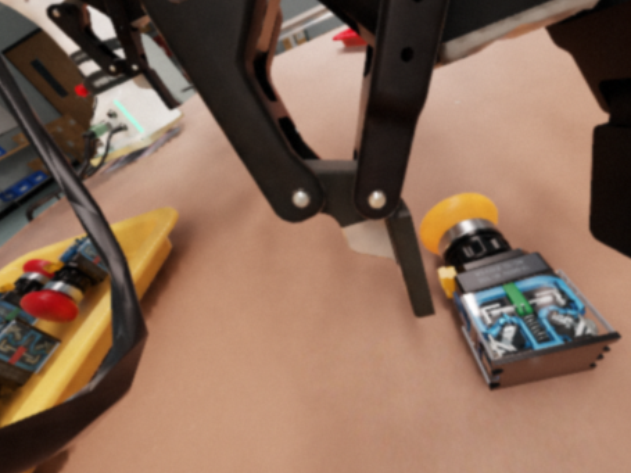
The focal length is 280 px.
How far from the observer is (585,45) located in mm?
68

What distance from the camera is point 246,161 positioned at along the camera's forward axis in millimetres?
69

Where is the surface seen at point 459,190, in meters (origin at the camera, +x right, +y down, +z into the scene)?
(0.101, -0.032, 0.192)

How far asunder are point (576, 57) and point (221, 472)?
193 millimetres

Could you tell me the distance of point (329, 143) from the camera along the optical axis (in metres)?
0.34

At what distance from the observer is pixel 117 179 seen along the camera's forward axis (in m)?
0.62

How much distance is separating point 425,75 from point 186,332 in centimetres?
20.3

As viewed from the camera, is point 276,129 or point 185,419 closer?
point 276,129

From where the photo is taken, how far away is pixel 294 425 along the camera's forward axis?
0.13m

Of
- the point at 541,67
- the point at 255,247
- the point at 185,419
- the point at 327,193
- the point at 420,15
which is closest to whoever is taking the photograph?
the point at 420,15

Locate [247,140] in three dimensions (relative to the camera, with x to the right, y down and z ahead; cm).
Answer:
(-1.5, -2.2, 6.7)

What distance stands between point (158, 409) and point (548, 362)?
18.6 cm

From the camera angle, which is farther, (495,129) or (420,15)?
(495,129)

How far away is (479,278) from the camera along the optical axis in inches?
4.21

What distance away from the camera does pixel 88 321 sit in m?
0.19

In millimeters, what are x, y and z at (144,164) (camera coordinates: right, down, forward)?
(-361, -154, 629)

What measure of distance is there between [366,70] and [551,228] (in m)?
0.14

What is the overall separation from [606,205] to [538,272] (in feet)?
0.10

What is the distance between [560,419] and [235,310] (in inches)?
6.77

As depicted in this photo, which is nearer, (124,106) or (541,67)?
(541,67)

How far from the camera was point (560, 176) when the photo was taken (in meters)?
0.17

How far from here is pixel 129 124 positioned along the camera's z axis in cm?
67.5

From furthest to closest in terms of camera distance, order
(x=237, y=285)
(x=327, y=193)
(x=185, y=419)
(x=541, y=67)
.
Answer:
(x=541, y=67), (x=237, y=285), (x=185, y=419), (x=327, y=193)
